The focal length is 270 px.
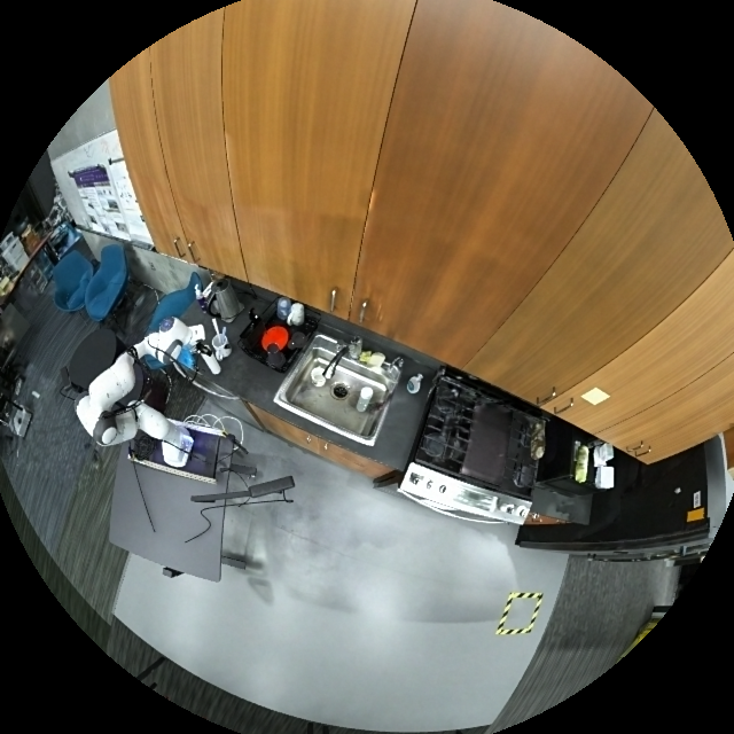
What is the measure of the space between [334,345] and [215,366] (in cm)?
66.7

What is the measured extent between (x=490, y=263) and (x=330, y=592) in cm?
223.6

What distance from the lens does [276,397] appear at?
130.1 cm

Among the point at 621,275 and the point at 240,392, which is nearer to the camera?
the point at 621,275

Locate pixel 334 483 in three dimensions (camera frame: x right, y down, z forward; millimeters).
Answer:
(-254, 905, 1933)

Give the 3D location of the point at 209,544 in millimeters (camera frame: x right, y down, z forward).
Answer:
(-800, 899, 980)

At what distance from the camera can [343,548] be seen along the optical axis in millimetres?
1693

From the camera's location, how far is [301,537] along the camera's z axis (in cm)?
168.5

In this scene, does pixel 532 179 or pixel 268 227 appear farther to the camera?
pixel 268 227

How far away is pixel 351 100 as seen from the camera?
0.348 meters

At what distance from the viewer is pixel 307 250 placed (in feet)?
2.468

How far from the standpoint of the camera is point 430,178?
454mm

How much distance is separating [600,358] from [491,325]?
0.392 meters

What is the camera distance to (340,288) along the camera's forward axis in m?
0.844

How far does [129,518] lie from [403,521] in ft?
6.320

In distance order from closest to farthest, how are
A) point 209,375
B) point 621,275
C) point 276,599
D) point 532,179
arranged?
point 532,179, point 621,275, point 209,375, point 276,599

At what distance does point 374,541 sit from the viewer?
1752 millimetres
